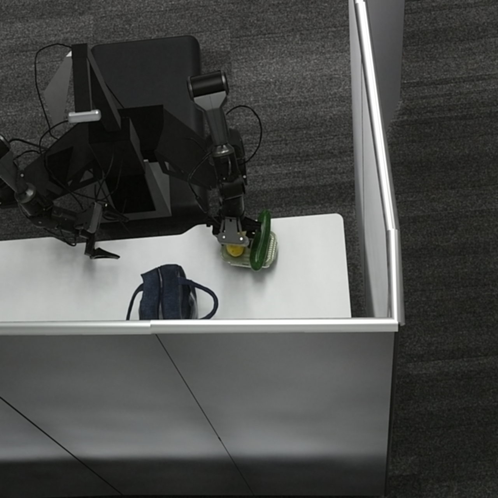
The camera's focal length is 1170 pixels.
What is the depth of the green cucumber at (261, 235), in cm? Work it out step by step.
True span ≈ 17.3 cm
Opposite edges: (254, 271), (267, 209)
Apparent span = √((267 - 254)² + (271 - 209)²) = 63 px
Distance = focal length · true span / apparent span = 1170 · 17.3 / 63 = 321.3 cm
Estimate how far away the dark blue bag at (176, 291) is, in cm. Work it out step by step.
True span ≈ 20.3 cm
Opposite edges: (133, 292), (212, 291)
Apparent span = √((212 - 133)² + (292 - 291)²) = 79 px
Distance = focal length · true span / apparent span = 1170 · 20.3 / 79 = 300.6 cm
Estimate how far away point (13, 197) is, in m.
3.229
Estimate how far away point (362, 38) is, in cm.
204.7
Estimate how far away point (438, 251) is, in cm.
385.5
